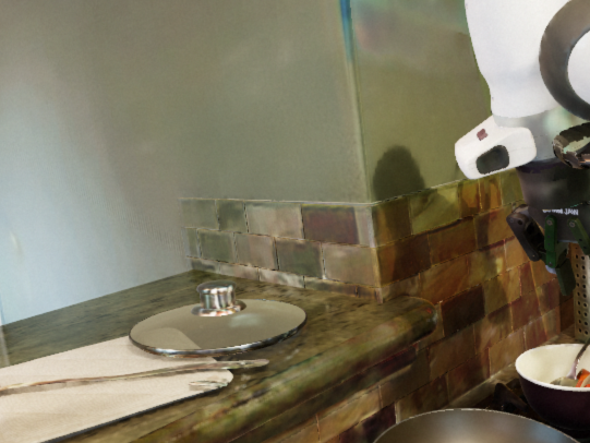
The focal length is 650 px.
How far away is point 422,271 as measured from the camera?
2.661 ft

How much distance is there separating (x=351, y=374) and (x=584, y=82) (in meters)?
0.35

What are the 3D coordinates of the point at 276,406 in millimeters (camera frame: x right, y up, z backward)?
(-16, -164, -578)

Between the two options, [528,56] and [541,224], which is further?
[541,224]

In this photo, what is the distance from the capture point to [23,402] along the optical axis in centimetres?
58.7

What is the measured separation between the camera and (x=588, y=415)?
59.3 centimetres

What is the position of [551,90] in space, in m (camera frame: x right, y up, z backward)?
(0.192, 0.099, -0.481)

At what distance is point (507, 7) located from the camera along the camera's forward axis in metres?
0.53

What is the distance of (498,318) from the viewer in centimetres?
92.7

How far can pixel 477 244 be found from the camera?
88.3 centimetres

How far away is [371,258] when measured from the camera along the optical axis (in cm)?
77.1

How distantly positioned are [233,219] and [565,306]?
22.44 inches

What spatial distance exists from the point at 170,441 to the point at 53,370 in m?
0.20

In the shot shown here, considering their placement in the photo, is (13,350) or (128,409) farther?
(13,350)

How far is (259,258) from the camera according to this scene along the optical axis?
94.0cm

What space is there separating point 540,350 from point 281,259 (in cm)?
36.5

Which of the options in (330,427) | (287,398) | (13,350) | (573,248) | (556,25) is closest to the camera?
(556,25)

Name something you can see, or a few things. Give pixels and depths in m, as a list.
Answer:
- metal spoon (569, 379): 0.664 m
- grey lid (202, 328): 0.664 m
